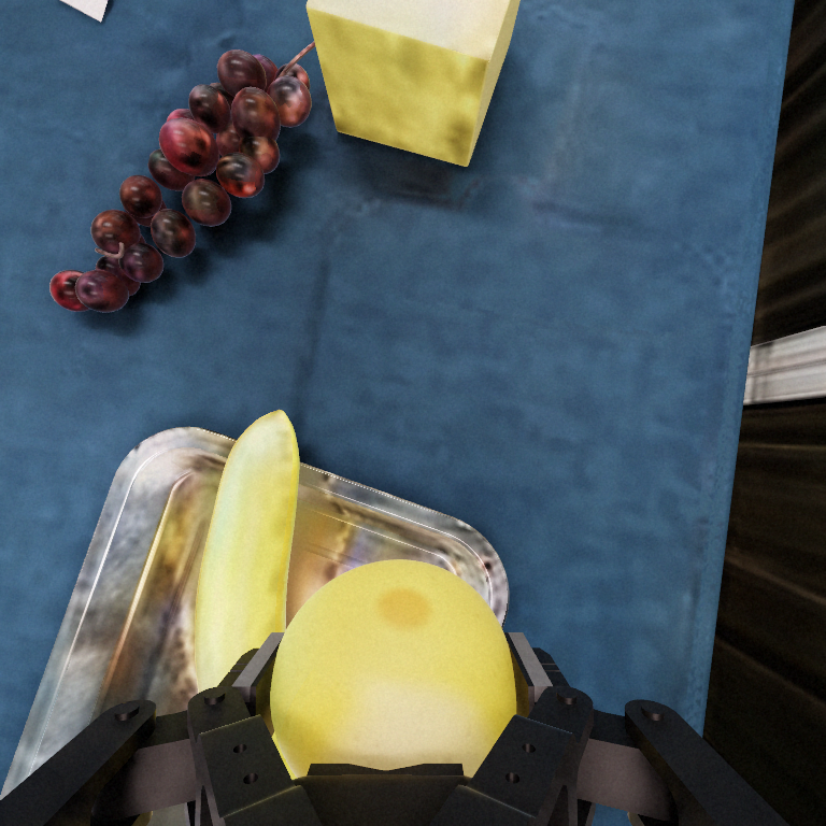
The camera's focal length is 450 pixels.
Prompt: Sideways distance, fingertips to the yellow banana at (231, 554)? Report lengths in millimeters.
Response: Left 67 mm.

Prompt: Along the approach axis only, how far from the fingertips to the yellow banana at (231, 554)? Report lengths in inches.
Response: 0.8 in.

